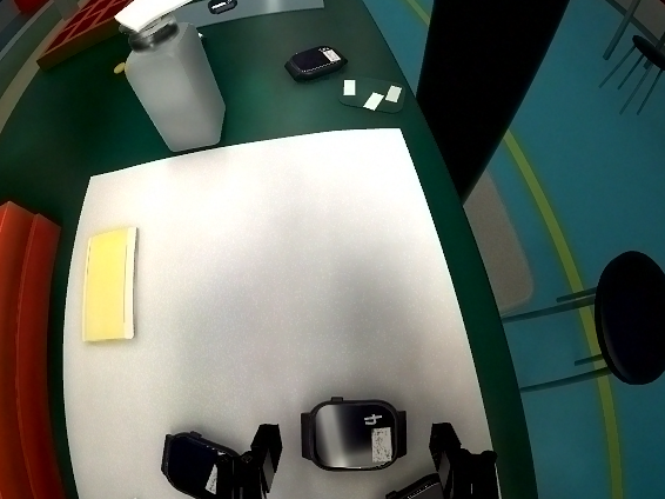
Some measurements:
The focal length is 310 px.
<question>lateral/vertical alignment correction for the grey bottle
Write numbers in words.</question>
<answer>twelve centimetres to the left; twenty centimetres up</answer>
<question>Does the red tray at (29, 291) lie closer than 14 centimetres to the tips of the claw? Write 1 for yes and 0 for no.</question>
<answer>0</answer>
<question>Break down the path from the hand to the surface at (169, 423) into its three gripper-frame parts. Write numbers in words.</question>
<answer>eleven centimetres to the left; two centimetres down; two centimetres forward</answer>
